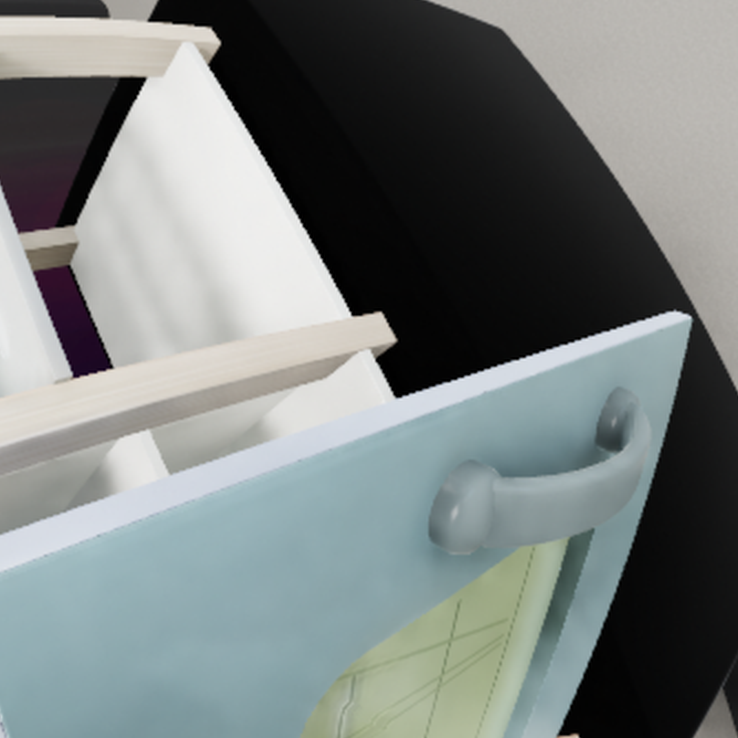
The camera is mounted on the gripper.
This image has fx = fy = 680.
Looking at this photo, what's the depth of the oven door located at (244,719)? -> Roughly 10.5 cm
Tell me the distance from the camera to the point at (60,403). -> Roughly 24.6 cm
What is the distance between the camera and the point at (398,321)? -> Roughly 38.4 cm
